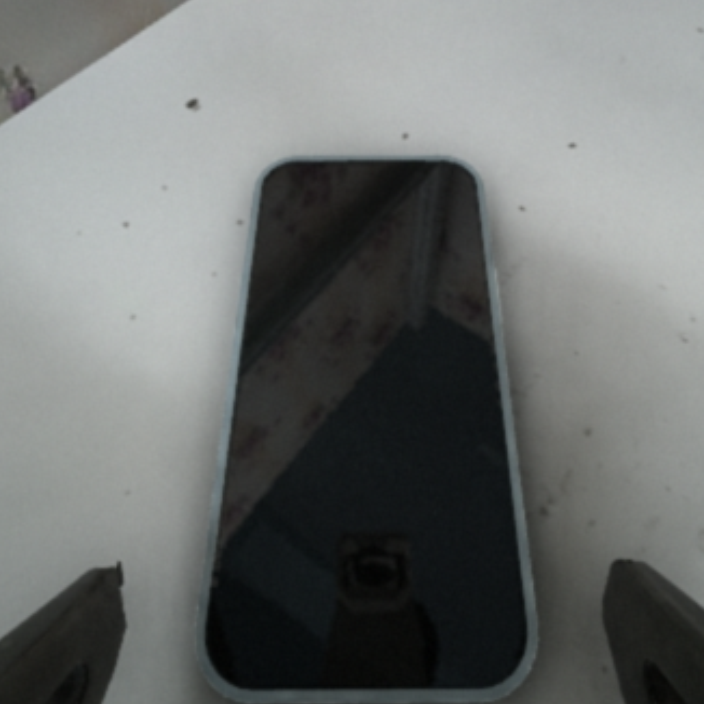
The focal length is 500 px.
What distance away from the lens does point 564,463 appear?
13.3 centimetres

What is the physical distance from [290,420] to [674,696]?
9.2 centimetres

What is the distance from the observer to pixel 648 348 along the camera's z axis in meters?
0.144

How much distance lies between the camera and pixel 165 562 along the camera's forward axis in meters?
0.129

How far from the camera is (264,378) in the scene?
136mm

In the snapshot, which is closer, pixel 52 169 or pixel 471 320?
pixel 471 320

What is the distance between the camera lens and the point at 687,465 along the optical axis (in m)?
0.130

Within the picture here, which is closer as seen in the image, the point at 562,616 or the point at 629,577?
the point at 629,577

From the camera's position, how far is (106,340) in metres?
0.155

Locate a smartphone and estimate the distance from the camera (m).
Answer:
(424, 551), 0.117 m

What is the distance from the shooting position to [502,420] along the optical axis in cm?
12.8

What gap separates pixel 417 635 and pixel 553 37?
224mm

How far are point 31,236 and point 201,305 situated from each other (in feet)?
0.217

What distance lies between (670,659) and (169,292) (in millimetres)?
150

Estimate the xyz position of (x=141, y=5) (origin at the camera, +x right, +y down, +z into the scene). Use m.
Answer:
(-0.113, -0.188, 0.271)

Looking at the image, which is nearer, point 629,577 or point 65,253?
point 629,577

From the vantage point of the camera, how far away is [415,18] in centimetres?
20.9

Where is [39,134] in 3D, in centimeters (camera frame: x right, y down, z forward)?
(-11.5, -8.1, 19.1)

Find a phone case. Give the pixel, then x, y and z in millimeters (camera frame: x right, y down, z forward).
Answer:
[491,694], at (29, 69, 105)
